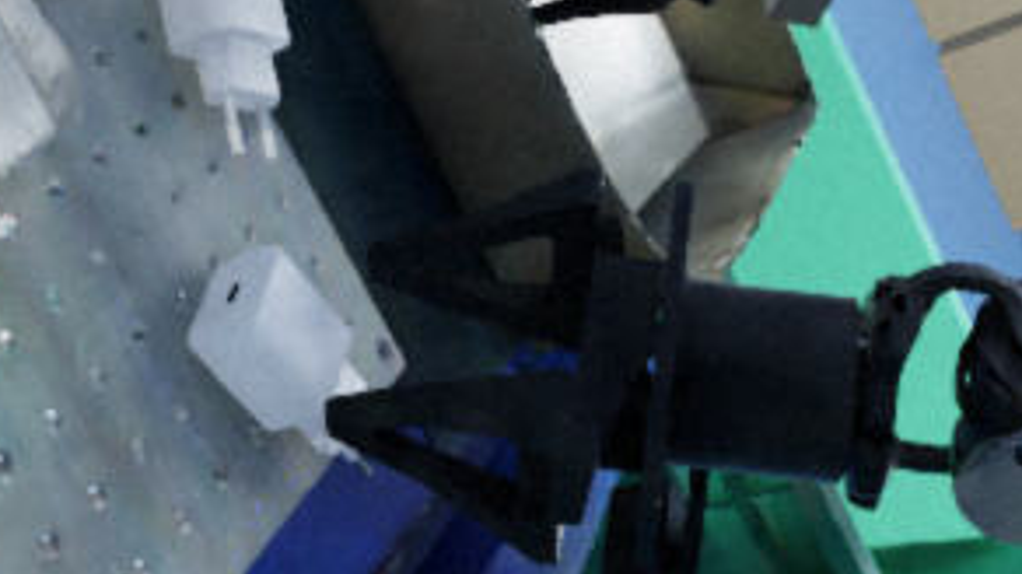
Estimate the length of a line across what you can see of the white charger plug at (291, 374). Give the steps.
True size ≈ 4.1 cm
Edges: (248, 411), (346, 327)
Size in the image = √((346 − 248)² + (411 − 327)²) = 129 px
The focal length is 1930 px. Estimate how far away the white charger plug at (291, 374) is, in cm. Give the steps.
Depth = focal length × true size / size in the image = 1930 × 4.1 / 129 = 61.3 cm
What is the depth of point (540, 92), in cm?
76.4
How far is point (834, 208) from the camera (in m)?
1.485
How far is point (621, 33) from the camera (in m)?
0.959
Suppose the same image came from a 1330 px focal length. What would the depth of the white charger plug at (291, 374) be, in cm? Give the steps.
Depth = focal length × true size / size in the image = 1330 × 4.1 / 129 = 42.3 cm
